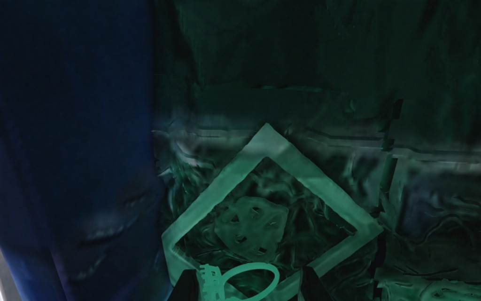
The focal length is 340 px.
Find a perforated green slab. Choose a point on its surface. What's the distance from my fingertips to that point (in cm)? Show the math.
Where the fingertips would meet: pixel (250, 285), depth ≈ 11.4 cm
Perforated green slab: pixel (246, 213), depth ≈ 10.2 cm
Forward = object depth - fingertip depth = 10.2 - 11.4 = -1.2 cm
Right of the fingertips ≈ -0.1 cm
Down from the fingertips ≈ -2.7 cm
Distance = √(forward² + right² + down²) = √((-1.2)² + (-0.1)² + (-2.7)²) = 3.0 cm
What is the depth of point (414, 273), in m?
0.101
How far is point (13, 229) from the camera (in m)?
0.070
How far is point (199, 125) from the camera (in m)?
0.098
